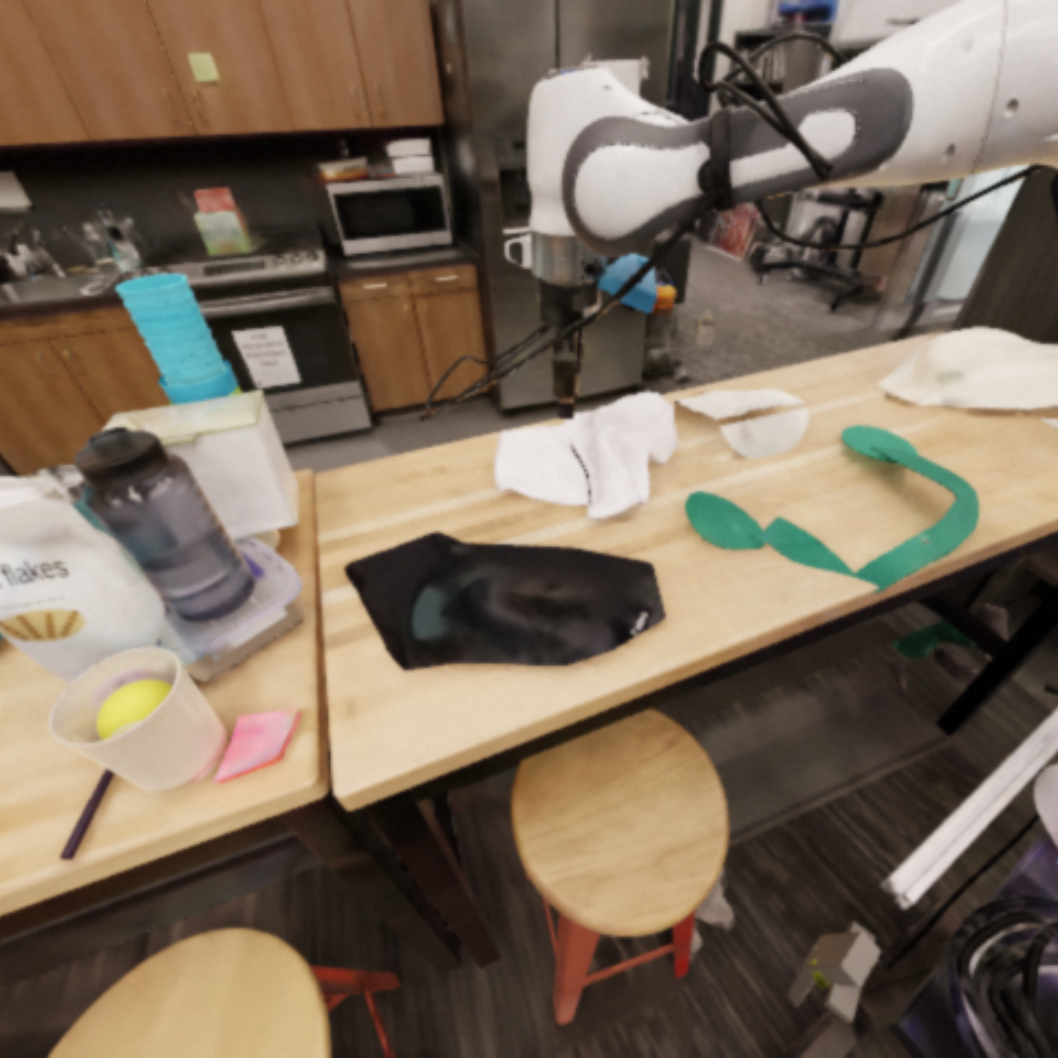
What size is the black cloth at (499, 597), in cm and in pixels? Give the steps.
Actual size ≈ 39.1 cm
Edges: (361, 602), (660, 593)
Apparent size = √((660 - 361)² + (602 - 593)²) = 299 px
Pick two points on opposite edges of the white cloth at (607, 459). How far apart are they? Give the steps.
Actual size ≈ 32.1 cm
Edges: (498, 490), (676, 440)
Apparent size = √((676 - 498)² + (490 - 440)²) = 185 px
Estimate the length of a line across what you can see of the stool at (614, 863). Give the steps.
Actual size ≈ 28.8 cm
Edges: (533, 883), (729, 837)
Apparent size = √((729 - 533)² + (883 - 837)²) = 201 px
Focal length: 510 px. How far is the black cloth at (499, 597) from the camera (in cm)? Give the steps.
Depth = focal length × actual size / apparent size = 510 × 39.1 / 299 = 66.7 cm
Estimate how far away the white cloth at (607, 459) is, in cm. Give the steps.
Depth = focal length × actual size / apparent size = 510 × 32.1 / 185 = 88.5 cm
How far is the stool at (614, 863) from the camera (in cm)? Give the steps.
Depth = focal length × actual size / apparent size = 510 × 28.8 / 201 = 73.1 cm
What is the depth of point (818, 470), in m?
0.879
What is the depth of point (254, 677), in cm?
60.7
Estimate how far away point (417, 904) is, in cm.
88.1
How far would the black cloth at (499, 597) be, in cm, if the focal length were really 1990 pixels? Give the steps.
Depth = focal length × actual size / apparent size = 1990 × 39.1 / 299 = 260.2 cm
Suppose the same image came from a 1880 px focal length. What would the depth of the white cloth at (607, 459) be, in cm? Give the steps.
Depth = focal length × actual size / apparent size = 1880 × 32.1 / 185 = 326.2 cm
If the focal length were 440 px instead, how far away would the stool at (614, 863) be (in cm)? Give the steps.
Depth = focal length × actual size / apparent size = 440 × 28.8 / 201 = 63.0 cm
